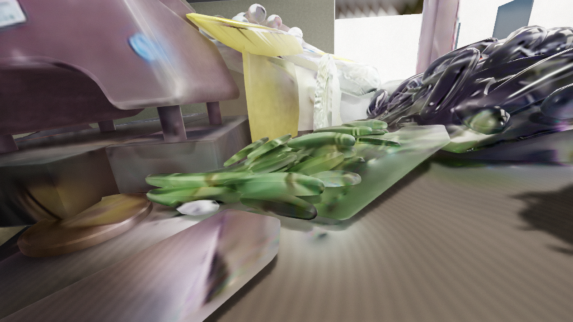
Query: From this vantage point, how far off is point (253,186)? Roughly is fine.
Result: 7 inches
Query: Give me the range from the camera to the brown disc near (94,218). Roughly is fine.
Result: 8 inches
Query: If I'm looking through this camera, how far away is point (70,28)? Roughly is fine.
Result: 6 inches
